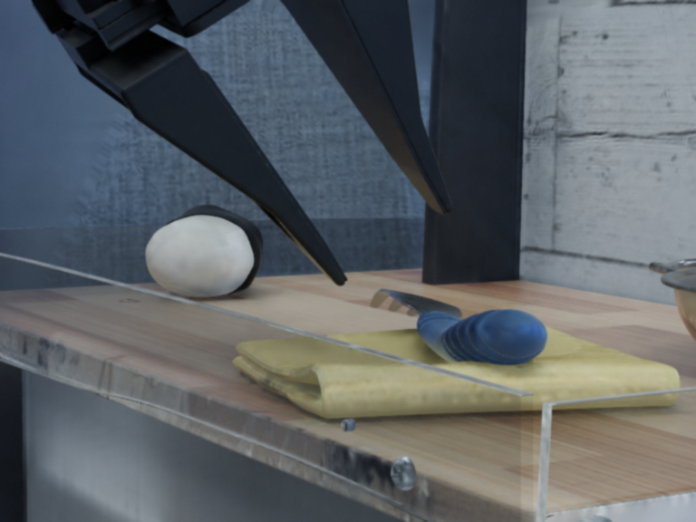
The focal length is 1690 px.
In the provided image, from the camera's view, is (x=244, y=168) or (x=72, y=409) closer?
(x=244, y=168)

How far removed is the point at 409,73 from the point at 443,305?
96 mm

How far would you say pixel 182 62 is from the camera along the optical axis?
43.2 centimetres

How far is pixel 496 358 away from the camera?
1.409ft

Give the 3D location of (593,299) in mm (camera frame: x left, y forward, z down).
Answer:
(-99, 679, 15)

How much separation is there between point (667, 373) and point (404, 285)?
28.3cm

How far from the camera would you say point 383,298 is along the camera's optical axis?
1.769 ft

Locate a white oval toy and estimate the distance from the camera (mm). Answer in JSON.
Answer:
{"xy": [217, 246], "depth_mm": 662}

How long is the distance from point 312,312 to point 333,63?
16.2 cm

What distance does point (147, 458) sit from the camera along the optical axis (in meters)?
0.54

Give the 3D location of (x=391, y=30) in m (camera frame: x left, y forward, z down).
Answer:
(-0.012, 0.446, -0.061)

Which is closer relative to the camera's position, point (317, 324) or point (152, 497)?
point (152, 497)

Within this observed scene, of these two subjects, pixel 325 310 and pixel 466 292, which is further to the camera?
pixel 466 292

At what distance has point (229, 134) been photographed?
0.44 meters

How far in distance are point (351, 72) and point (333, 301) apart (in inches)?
8.01

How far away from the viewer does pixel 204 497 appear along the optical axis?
507 millimetres

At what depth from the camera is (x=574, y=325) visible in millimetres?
601

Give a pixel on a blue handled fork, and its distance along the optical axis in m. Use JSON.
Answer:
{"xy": [516, 339], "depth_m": 0.419}

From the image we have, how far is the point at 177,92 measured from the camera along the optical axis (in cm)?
43.3
